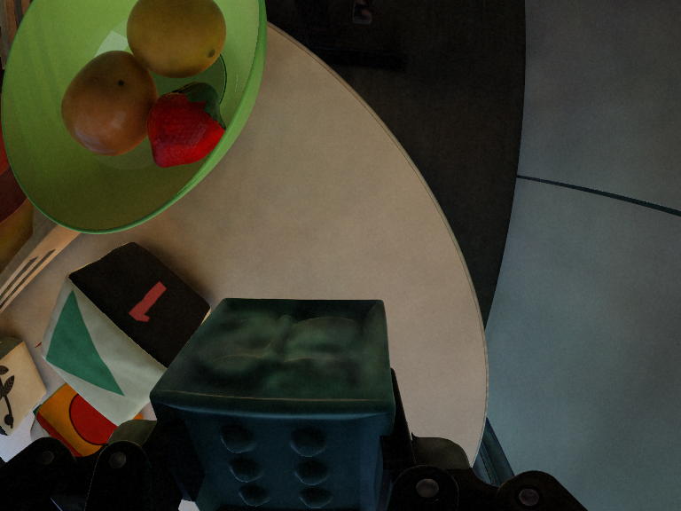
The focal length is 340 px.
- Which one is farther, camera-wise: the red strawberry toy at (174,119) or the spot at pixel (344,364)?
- The red strawberry toy at (174,119)
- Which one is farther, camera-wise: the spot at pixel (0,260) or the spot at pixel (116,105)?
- The spot at pixel (0,260)
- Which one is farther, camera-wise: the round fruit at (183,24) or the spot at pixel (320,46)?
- The spot at pixel (320,46)
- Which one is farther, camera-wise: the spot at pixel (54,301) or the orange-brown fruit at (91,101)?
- The spot at pixel (54,301)
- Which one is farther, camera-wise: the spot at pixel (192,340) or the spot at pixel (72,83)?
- The spot at pixel (72,83)
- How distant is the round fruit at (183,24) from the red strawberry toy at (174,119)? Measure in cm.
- 4.8 cm
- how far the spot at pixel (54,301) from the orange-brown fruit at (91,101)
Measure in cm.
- 21.0 cm
